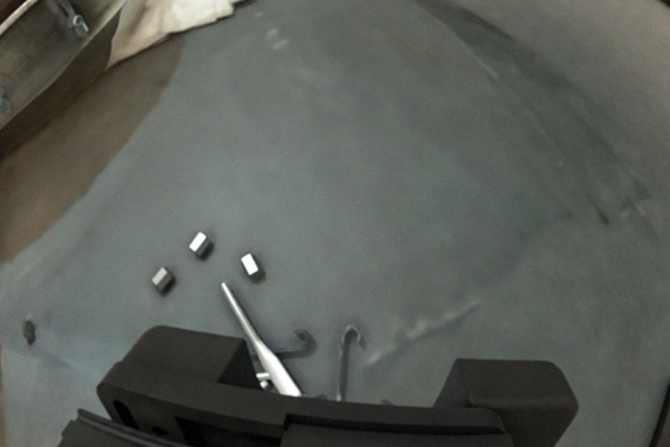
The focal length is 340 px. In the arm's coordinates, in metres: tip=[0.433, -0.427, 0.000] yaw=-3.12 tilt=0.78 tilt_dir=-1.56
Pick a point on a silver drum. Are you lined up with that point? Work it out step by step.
Silver drum: at (83, 20)
Spot straight below the gripper: (353, 397)
Gap right in the image ≈ -0.306 m
Gap up in the image ≈ 0.283 m
Image right, in the arm's axes = (cos(yaw), sin(yaw)) = (cos(-3.12), sin(-3.12)) = (-1.000, -0.022)
Image up, in the arm's axes = (-sin(yaw), cos(yaw)) = (0.022, -1.000)
Move = gap right · image right + gap up · image up = -0.306 · (-1.000, -0.022) + 0.283 · (0.022, -1.000) = (0.312, -0.276) m
Goal = tip + move = (0.433, -0.427) + (0.312, -0.276) = (0.745, -0.703) m
Length of the move = √(0.312² + (-0.276)²) = 0.417 m
Lined up (within 0.02 m)? 0.417 ≥ 0.02, so no
